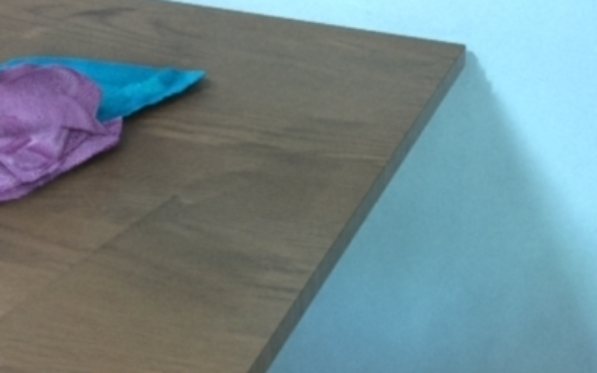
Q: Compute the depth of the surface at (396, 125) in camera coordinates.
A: Roughly 1.5 meters.
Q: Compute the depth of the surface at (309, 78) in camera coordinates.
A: Roughly 1.6 meters.
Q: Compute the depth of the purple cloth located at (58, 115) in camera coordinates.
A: Roughly 1.5 meters.
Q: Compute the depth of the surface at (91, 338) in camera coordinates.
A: Roughly 1.2 meters.
